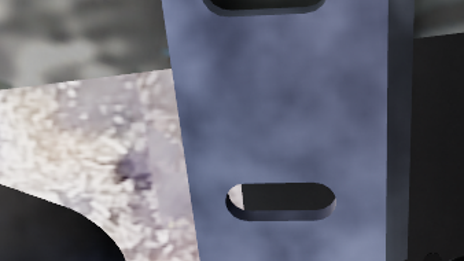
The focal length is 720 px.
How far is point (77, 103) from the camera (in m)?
0.937
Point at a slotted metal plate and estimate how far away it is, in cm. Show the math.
Location: (323, 121)
Edge pixels: (170, 63), (412, 63)
Size in pixels = 412 - 170 = 242 px
Actual size: about 3.3 cm
Depth = focal length * actual size / size in pixels = 720 * 3.3 / 242 = 9.8 cm
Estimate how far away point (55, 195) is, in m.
1.013
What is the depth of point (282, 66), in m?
0.096
